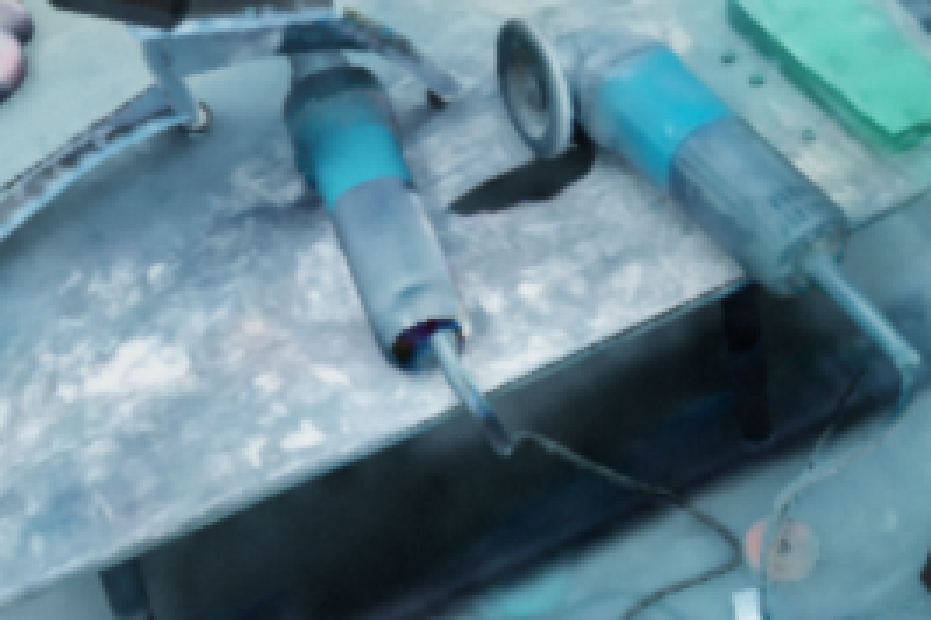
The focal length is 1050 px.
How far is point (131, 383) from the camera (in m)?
0.645
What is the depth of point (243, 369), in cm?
64.0
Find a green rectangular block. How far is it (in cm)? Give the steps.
Pixel: (768, 12)
Edges: (807, 98), (885, 14)
Size in the image = √((885 - 807)² + (98 - 14)²) = 115 px
Physical size ≈ 7.5 cm
Distance from the camera = focal length · physical size / size in the image = 1050 · 7.5 / 115 = 68.5 cm
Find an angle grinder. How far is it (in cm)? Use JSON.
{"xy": [712, 141], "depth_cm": 59.7}
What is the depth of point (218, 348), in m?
0.653
